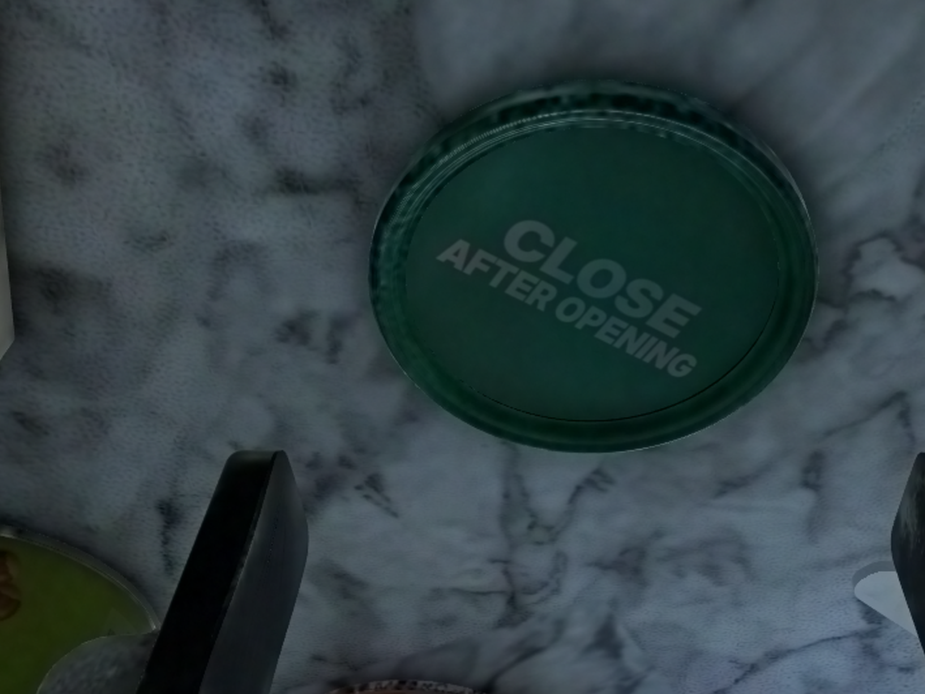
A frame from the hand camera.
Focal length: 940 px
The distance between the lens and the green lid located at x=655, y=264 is 7.2in.
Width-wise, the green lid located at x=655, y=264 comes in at 3.4in.
